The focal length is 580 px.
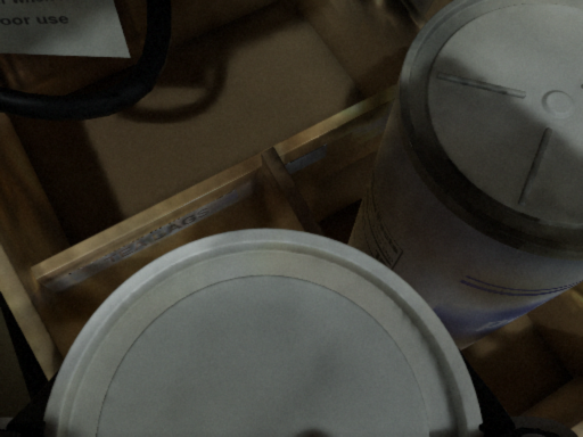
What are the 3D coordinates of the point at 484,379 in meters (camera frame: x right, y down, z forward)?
(0.096, 0.080, 0.289)

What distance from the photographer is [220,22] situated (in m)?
0.365

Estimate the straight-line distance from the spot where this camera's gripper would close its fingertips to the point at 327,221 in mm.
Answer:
179

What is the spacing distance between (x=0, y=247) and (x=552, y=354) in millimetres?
257

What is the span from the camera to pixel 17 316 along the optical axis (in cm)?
18.6

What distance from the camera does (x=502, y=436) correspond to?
0.095 m

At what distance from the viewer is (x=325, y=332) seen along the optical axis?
10.9 cm

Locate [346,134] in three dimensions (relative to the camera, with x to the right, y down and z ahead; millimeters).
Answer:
(23, -35, 241)

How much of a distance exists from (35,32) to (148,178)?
0.161 meters

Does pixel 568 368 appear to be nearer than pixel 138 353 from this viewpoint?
No

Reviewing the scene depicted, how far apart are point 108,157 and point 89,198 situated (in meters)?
0.027

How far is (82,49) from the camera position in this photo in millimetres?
177

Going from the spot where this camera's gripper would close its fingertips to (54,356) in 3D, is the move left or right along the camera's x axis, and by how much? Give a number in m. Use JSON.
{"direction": "left", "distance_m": 0.071}

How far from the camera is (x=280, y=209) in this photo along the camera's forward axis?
0.755 ft

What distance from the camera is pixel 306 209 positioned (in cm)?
21.1

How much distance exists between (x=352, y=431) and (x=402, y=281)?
29 millimetres

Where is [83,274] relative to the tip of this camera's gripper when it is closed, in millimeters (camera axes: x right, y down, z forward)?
(-73, -17, 73)

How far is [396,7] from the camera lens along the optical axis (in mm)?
270

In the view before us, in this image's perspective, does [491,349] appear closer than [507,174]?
No

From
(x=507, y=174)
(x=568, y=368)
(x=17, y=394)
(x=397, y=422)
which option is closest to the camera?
(x=397, y=422)

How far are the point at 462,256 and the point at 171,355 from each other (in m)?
0.077

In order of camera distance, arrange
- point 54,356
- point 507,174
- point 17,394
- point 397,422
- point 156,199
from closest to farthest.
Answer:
point 397,422 < point 507,174 < point 54,356 < point 17,394 < point 156,199

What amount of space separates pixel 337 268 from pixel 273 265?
0.013 meters

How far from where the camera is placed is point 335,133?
0.766ft

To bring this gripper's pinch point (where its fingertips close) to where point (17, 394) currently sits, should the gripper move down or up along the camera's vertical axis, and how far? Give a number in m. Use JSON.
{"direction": "down", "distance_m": 0.040}

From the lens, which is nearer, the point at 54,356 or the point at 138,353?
the point at 138,353

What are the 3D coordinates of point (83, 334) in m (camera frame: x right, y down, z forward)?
(-0.038, 0.021, 0.107)
